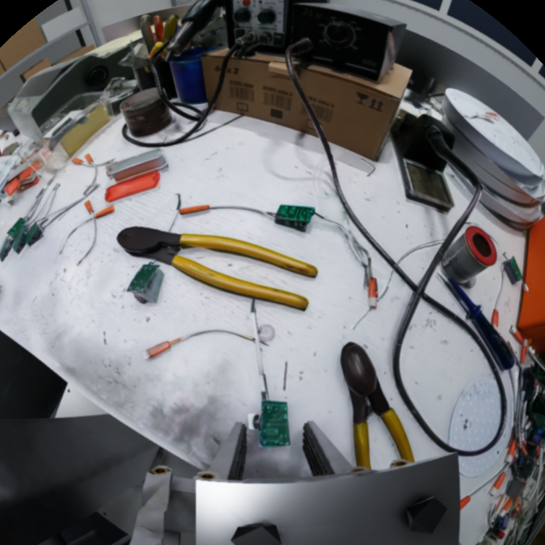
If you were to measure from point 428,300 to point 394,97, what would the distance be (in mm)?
212

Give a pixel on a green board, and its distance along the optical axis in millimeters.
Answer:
[275,420], 155 millimeters

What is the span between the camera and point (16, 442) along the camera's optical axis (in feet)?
0.48

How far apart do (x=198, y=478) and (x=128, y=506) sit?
2.322ft

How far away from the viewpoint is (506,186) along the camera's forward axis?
0.766ft

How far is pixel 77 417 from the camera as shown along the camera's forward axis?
0.33m

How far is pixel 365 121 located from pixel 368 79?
5.5 centimetres

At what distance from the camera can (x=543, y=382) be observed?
0.522ft

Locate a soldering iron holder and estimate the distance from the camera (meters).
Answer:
(410,144), 0.275 meters

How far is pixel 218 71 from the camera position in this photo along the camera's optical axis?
0.27 meters

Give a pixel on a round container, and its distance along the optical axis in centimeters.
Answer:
(490, 134), 24.8 centimeters

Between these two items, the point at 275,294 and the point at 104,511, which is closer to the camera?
the point at 275,294

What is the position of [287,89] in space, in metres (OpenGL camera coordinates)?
(0.020, 0.229, -0.263)

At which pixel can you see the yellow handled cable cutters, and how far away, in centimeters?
(145, 244), 21.5 centimeters

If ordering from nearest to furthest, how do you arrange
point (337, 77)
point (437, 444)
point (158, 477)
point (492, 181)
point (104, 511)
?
1. point (158, 477)
2. point (437, 444)
3. point (337, 77)
4. point (492, 181)
5. point (104, 511)

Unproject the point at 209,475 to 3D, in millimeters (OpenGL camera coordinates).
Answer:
(-22, -72, -69)

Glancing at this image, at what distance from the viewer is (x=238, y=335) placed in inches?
7.55

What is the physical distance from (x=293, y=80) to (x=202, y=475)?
284 millimetres

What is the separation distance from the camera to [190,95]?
1.082 feet

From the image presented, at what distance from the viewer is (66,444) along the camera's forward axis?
224 millimetres

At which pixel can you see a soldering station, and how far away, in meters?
(355, 46), 0.192 meters

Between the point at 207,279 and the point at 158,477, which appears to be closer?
the point at 158,477
